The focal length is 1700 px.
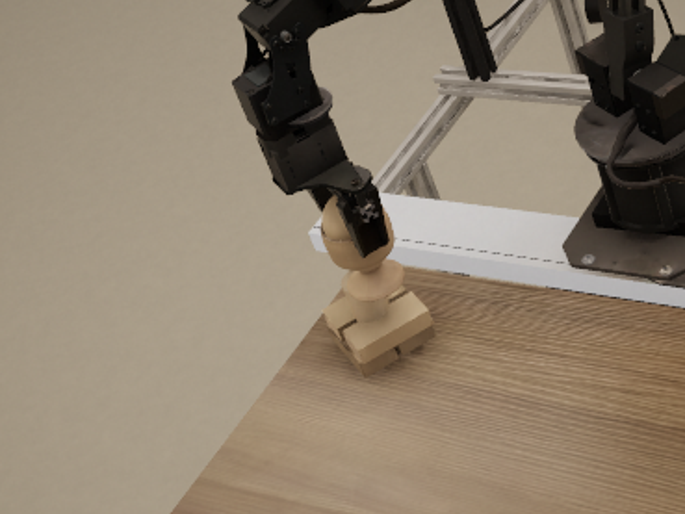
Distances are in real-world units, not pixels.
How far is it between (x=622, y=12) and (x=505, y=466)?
1.082 feet

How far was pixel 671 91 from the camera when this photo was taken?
118.7 cm

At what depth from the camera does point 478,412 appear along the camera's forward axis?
1186 mm

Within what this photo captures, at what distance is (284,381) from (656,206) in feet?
1.01

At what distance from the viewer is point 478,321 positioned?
1.26m

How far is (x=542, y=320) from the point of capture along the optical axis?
1.24 m

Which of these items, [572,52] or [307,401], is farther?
[572,52]

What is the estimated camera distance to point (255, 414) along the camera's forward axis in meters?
1.26

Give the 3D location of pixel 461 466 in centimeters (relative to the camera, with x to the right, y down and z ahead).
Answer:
(8.1, 14.3, 115.1)

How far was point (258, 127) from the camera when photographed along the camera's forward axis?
1090 millimetres

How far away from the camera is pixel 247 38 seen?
3.581 feet

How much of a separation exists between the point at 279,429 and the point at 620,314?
26.2 centimetres

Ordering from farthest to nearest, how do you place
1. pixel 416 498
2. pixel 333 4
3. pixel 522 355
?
1. pixel 522 355
2. pixel 416 498
3. pixel 333 4

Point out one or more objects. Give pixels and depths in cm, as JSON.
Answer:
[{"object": "wooden block", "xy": [342, 314], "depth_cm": 127.0}]

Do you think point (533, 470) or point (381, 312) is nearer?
point (533, 470)

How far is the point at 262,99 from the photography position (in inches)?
42.36

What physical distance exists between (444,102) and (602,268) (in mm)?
350

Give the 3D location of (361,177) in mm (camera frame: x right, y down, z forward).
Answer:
(12, -53, 1118)
